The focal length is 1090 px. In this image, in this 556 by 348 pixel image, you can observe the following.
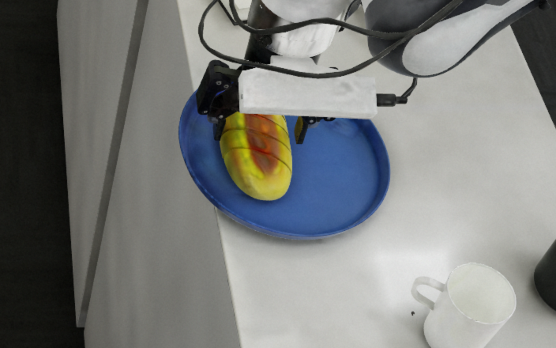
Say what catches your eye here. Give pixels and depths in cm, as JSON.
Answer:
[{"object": "white mug", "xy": [494, 301], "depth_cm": 111.8}]

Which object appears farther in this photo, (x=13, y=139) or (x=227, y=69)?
(x=13, y=139)

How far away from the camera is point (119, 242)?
1.79 m

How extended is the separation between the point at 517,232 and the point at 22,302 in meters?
1.29

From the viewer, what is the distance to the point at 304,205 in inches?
47.16

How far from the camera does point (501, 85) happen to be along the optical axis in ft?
4.62

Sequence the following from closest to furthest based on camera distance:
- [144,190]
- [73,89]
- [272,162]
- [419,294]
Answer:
[419,294] < [272,162] < [144,190] < [73,89]

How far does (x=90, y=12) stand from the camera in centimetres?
209.4

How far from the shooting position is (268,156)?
118.6cm

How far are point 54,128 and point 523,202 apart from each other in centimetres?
151.4

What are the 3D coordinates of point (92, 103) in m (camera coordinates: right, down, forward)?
(-0.349, -0.133, 2.048)

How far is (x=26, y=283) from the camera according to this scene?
7.471ft

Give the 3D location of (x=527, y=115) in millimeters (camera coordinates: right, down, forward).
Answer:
(317, -75, 1383)

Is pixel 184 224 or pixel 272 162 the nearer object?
pixel 272 162

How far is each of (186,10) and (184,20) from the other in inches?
0.71

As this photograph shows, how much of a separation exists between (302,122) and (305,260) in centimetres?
15.4

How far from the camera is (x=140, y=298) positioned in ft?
5.25

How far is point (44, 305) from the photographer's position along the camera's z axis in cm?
225.4
